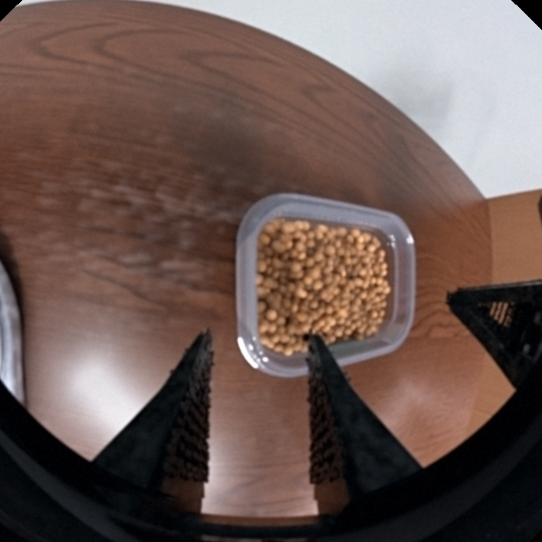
Which has more distance from the camera: the surface at (36, 280) or the surface at (113, 497)?

the surface at (36, 280)

Is the surface at (428, 195) nearer to the point the photo was taken from than the surface at (455, 69)?

no

What distance separates the surface at (267, 278) from the camera?

156 mm

Calculate the distance from the surface at (113, 497) to the surface at (455, 69).

453 mm

Estimate depth: the surface at (189, 66).

190 mm

How long would a straight line from the surface at (36, 280) to the surface at (189, 66) be?

241 mm

